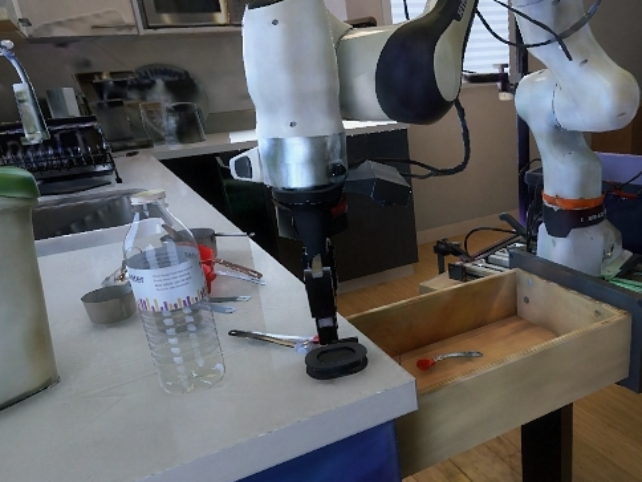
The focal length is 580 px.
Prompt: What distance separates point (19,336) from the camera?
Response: Around 634 mm.

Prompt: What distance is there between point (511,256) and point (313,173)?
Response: Around 554 mm, point to point.

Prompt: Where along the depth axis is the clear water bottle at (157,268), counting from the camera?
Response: Looks like 556 mm.

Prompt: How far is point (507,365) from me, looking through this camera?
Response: About 685 mm from the camera.

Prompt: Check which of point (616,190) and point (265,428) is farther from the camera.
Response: Farther: point (616,190)

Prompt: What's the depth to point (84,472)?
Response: It's about 511 mm away.

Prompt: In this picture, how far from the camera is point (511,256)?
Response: 1001 mm or so.

